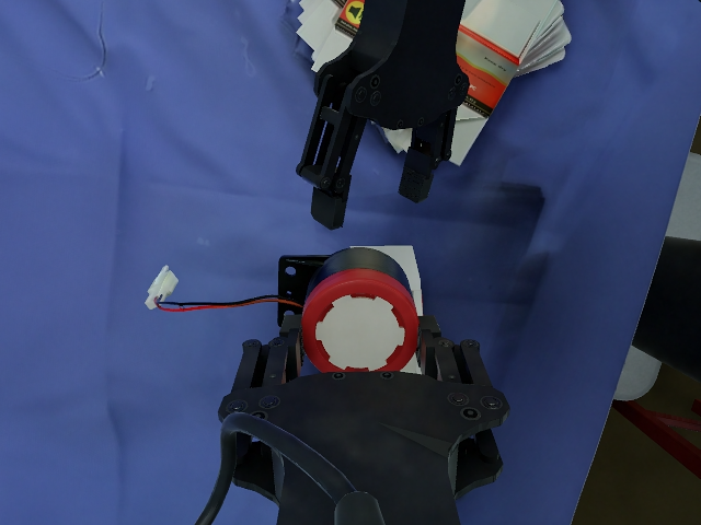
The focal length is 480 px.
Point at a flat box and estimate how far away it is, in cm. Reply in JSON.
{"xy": [310, 30], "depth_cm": 35.8}
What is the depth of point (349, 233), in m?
0.395
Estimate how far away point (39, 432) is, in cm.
42.1
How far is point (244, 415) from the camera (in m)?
0.092
